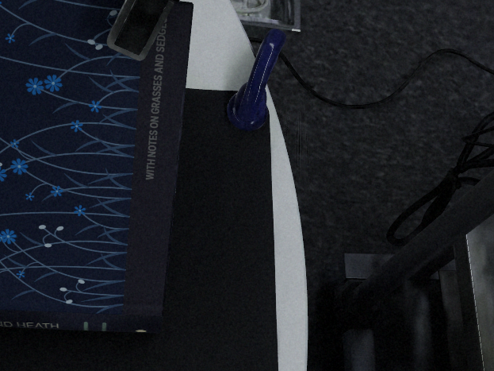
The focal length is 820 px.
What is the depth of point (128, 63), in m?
0.47
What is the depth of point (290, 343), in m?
0.60
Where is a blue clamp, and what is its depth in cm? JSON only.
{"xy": [251, 116], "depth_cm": 64.8}
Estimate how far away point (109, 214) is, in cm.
50.4
